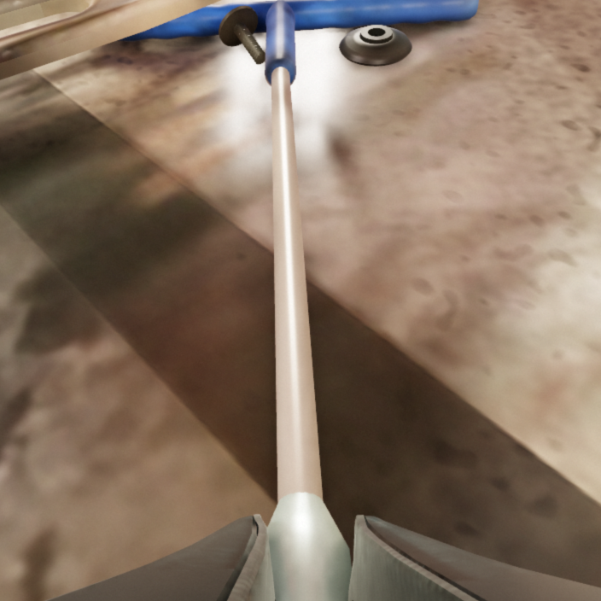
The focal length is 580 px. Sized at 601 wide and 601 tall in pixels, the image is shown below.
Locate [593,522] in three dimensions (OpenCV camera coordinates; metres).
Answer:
(0.065, 0.050, 0.130)

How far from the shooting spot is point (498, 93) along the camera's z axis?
24.3cm

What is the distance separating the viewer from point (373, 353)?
160 mm

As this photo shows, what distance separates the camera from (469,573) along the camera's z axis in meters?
0.045

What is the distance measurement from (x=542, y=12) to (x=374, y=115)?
118mm

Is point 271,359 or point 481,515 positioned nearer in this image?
point 481,515

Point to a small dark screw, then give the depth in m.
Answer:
(242, 20), 0.263 m

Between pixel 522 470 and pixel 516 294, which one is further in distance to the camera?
pixel 516 294

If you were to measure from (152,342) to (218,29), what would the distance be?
17.7 centimetres

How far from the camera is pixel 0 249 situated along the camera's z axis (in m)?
0.189

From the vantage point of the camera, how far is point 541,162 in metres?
0.213

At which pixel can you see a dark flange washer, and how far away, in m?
(385, 42), 0.259 m

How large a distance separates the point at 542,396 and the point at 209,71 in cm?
19.7

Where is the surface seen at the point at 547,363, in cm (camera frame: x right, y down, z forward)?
(6.6, 1.7, 15.7)

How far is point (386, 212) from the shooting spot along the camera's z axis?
0.197 m

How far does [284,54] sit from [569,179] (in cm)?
11.2

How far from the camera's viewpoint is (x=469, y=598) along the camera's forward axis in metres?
0.037

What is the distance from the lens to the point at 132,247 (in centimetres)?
18.8

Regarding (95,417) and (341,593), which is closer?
(341,593)
